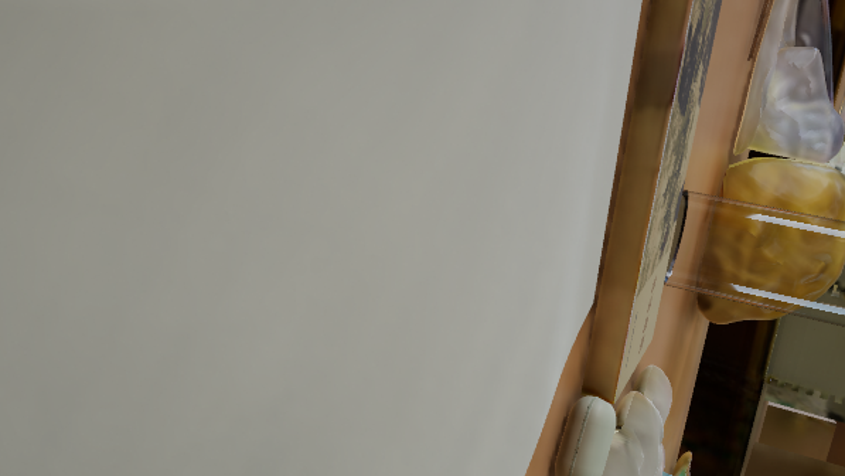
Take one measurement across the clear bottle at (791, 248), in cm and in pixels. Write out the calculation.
Real span ~ 6.6 cm
Endpoints: (779, 311), (799, 212)
Span in pixels = sqrt((799 - 779)**2 + (311 - 212)**2) = 101 px
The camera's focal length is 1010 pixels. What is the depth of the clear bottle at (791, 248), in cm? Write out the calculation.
Depth = focal length * real span / span in pixels = 1010 * 6.6 / 101 = 66.0 cm
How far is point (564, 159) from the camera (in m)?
0.273
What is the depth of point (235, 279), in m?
0.092
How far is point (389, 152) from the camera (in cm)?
12.8
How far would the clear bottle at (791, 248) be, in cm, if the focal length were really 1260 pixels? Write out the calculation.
Depth = focal length * real span / span in pixels = 1260 * 6.6 / 101 = 82.3 cm
